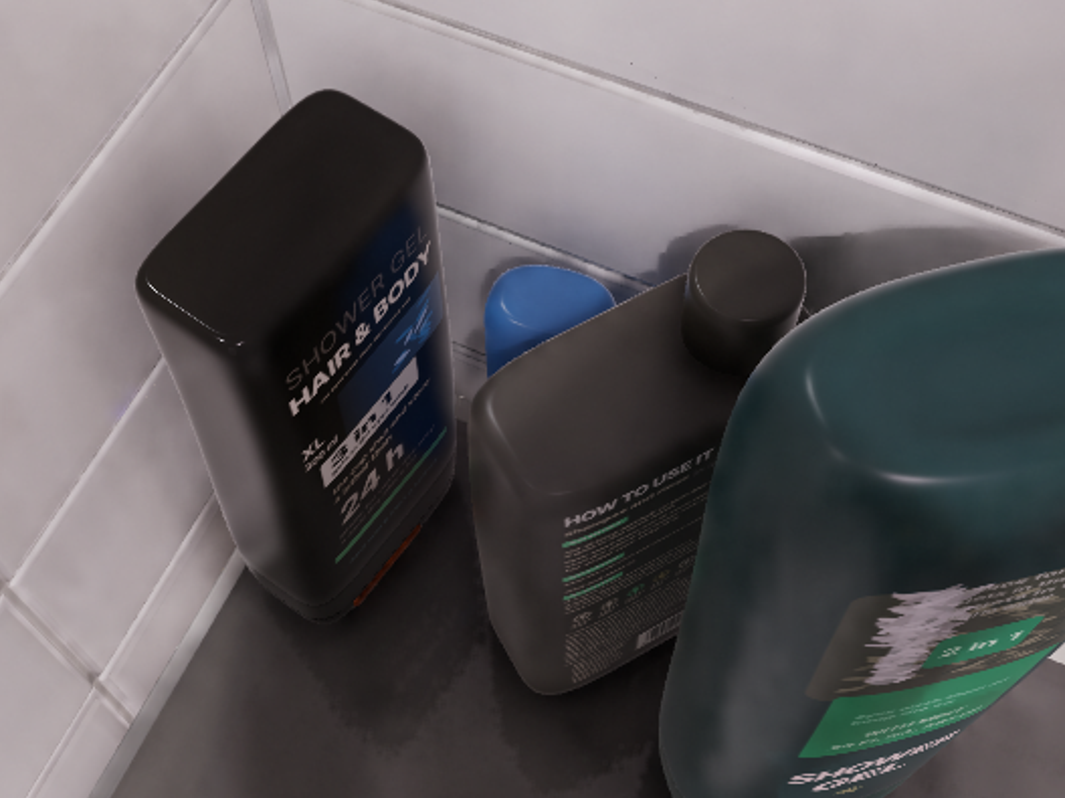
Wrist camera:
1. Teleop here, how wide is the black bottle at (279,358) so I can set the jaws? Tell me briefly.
Width-wise, the black bottle at (279,358) comes in at 2.8 inches.
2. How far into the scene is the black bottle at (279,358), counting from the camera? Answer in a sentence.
The black bottle at (279,358) lies at roughly 11.3 inches from the camera.
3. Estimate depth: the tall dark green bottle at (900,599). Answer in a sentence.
The photo places the tall dark green bottle at (900,599) at a depth of 8.4 inches.
